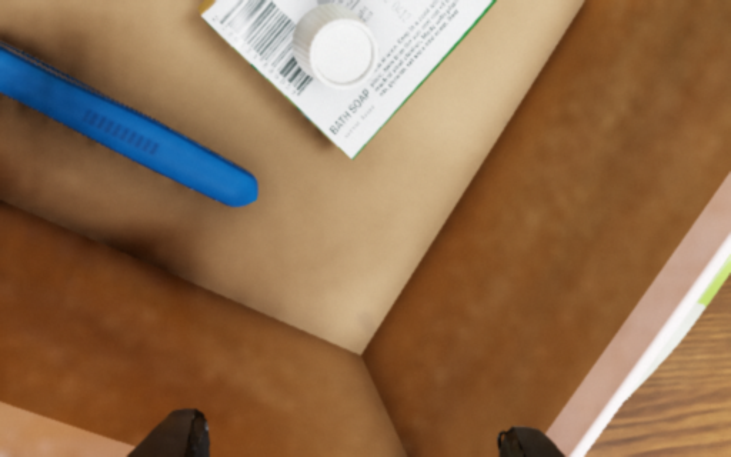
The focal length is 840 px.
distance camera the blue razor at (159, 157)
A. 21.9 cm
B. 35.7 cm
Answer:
A. 21.9 cm
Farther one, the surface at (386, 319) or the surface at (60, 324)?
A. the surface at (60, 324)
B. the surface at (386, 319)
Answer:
B. the surface at (386, 319)
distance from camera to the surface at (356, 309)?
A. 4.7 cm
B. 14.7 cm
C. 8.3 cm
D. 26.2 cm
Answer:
D. 26.2 cm
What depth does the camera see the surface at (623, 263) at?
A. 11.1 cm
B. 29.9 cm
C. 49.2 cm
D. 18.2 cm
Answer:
D. 18.2 cm
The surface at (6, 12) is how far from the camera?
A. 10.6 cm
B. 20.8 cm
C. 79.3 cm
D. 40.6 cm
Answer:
B. 20.8 cm
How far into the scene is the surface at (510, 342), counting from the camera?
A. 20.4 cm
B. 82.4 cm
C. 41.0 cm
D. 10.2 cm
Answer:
A. 20.4 cm
